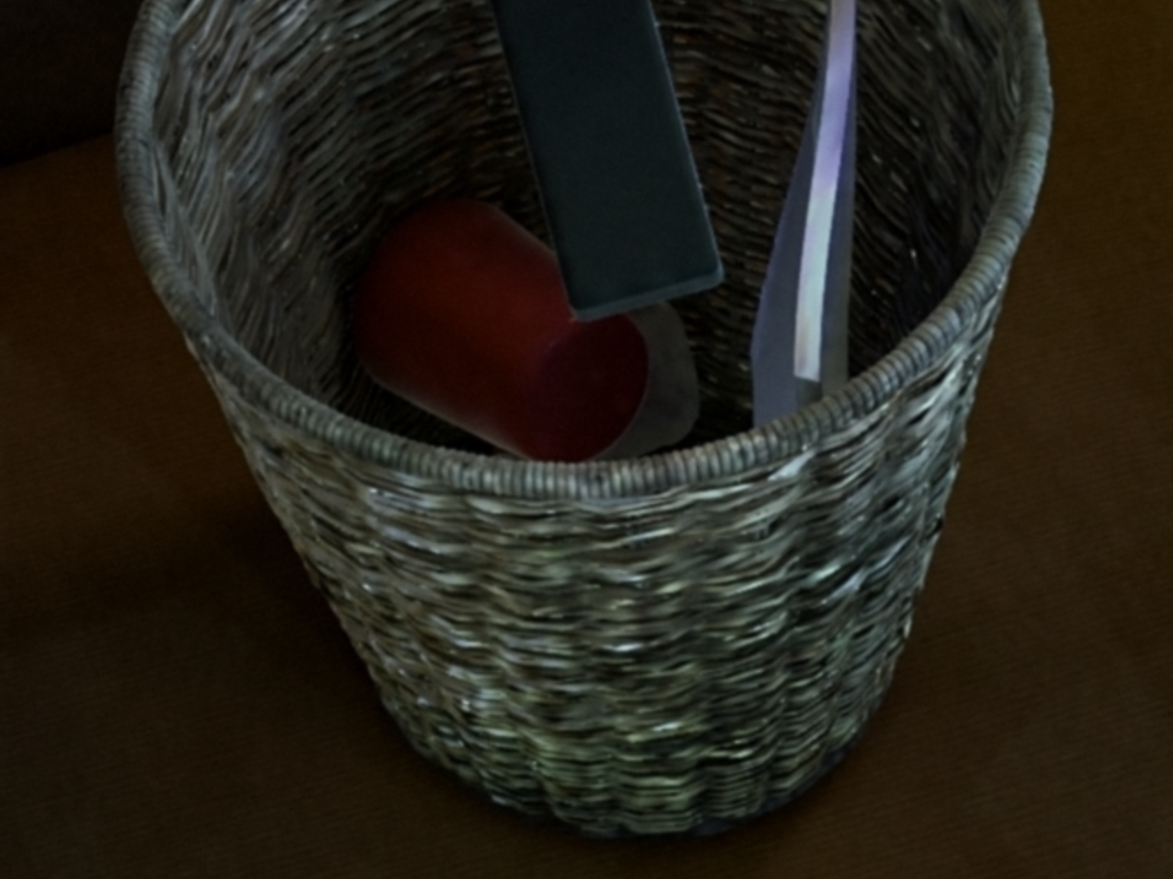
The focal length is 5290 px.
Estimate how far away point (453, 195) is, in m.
1.74
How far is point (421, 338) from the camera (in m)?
1.71
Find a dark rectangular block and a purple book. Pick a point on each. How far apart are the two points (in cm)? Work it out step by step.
Dark rectangular block: at (636, 179), depth ~ 141.6 cm
Purple book: at (820, 244), depth ~ 152.7 cm
Difference in the image plane ~ 5.4 cm
Depth difference = 152.7 - 141.6 = 11.1 cm
Straight-line distance = sqrt(difference in the image plane**2 + depth difference**2) = sqrt(5.4**2 + 11.1**2) = 12.3 cm
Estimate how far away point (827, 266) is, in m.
1.52
